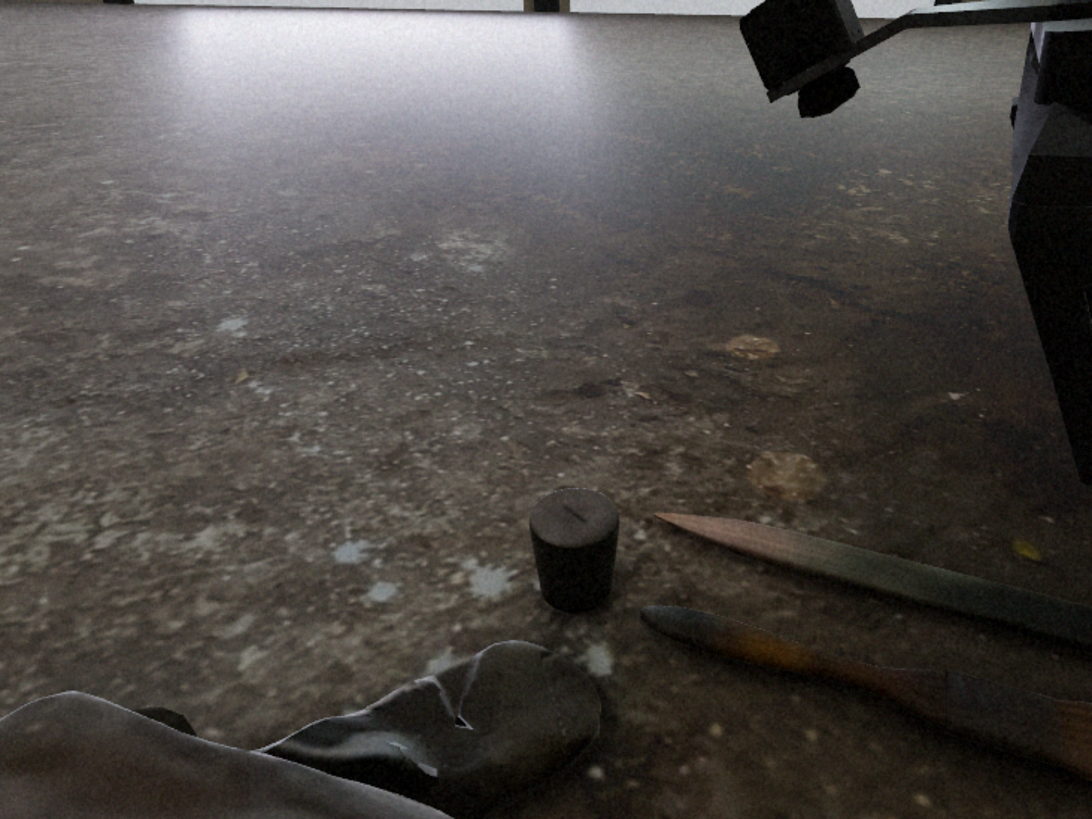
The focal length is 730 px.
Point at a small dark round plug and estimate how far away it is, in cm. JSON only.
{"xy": [581, 518], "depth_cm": 27.5}
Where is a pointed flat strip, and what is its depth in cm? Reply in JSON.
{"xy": [766, 539], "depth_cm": 31.9}
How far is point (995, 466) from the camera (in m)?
0.38
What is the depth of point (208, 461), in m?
0.36
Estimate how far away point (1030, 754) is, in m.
0.23
